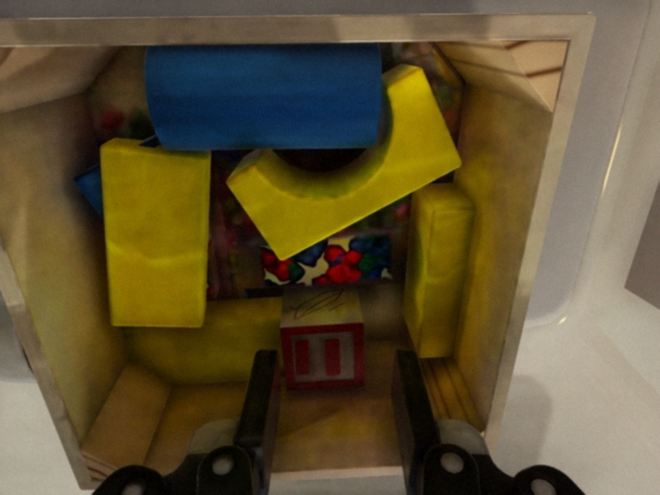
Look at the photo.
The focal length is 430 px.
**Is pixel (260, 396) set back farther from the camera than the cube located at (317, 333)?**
Nope.

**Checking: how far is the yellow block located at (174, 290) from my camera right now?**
14.0 cm.

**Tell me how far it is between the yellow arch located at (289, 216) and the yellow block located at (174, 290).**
4.8 cm.

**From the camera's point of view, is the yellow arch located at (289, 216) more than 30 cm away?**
Nope.

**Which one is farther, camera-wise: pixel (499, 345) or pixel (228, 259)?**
Pixel (228, 259).

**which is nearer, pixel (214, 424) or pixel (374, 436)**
Pixel (214, 424).

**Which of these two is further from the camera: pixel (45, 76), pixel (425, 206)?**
Pixel (425, 206).

